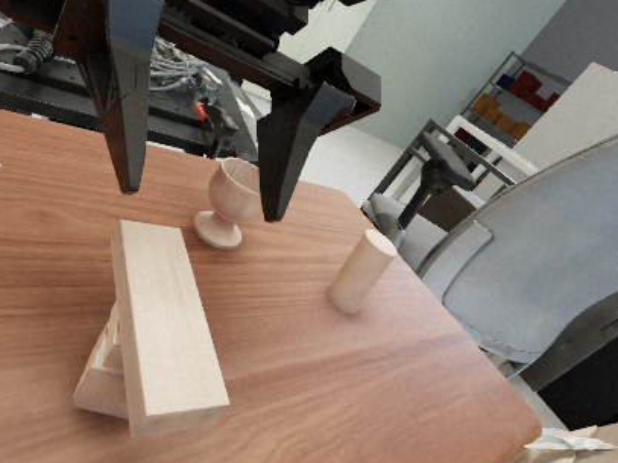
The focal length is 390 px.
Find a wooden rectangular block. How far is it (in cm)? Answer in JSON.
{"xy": [155, 387], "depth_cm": 12.4}
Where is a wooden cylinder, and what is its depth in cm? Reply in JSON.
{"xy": [368, 248], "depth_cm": 30.7}
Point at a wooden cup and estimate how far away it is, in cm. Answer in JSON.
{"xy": [237, 192], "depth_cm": 27.1}
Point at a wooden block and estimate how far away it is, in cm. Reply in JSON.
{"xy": [110, 359], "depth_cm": 14.9}
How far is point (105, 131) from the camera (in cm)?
16.6
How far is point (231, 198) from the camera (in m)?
0.273
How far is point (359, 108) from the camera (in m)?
0.239
